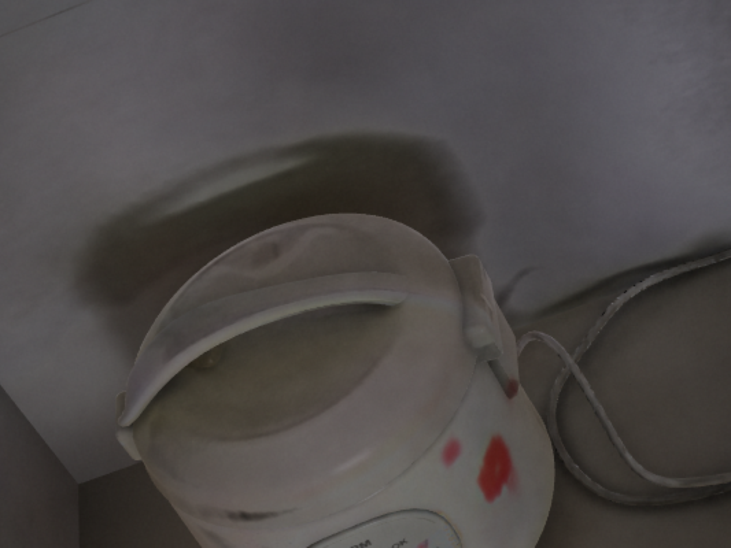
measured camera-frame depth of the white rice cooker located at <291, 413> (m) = 1.51
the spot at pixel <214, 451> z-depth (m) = 1.52
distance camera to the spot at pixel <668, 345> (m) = 1.72
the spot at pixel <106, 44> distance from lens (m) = 1.58
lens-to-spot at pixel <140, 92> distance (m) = 1.61
